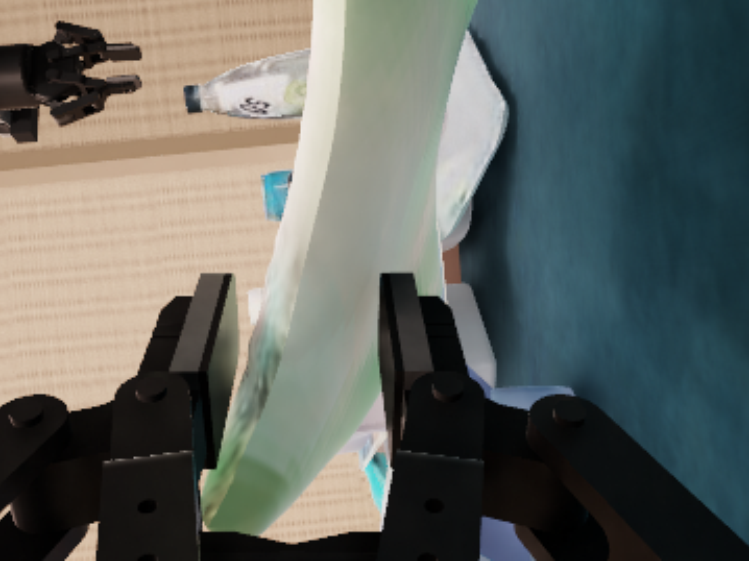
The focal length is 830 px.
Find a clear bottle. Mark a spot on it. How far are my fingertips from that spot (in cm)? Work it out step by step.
Where the fingertips would meet: pixel (307, 326), depth ≈ 17.3 cm
Clear bottle: pixel (255, 86), depth ≈ 81.5 cm
Ahead = object depth - fingertip depth = 81.5 - 17.3 = 64.2 cm
Right of the fingertips ≈ -7.1 cm
Down from the fingertips ≈ -18.5 cm
Straight-line distance = √(ahead² + right² + down²) = √(64.2² + (-7.1)² + (-18.5)²) = 67.2 cm
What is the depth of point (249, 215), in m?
2.000
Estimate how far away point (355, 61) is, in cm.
13.9
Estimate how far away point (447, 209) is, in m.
0.461
